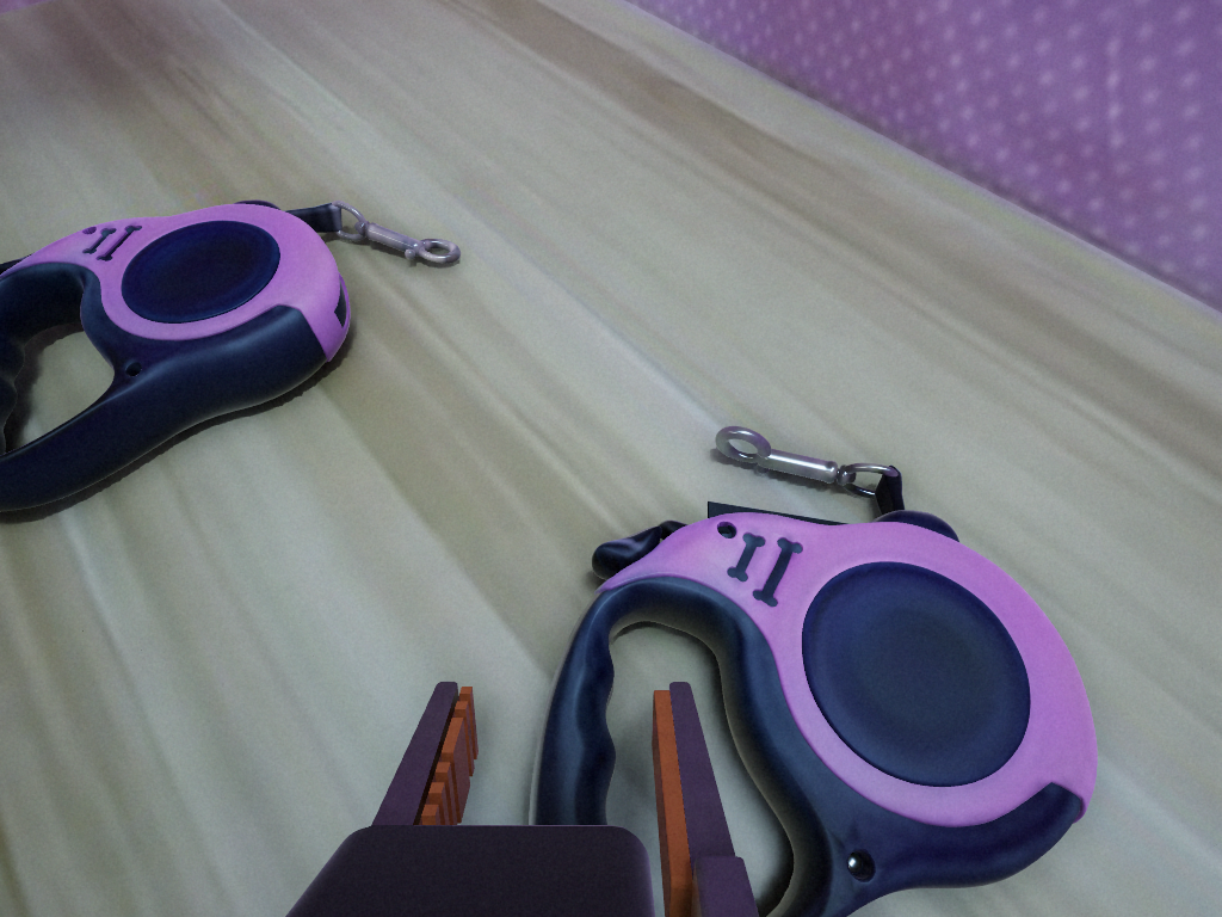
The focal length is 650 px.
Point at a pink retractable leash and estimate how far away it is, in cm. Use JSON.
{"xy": [940, 707], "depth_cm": 13.7}
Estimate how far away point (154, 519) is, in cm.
19.4
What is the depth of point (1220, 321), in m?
0.241
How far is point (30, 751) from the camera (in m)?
0.159
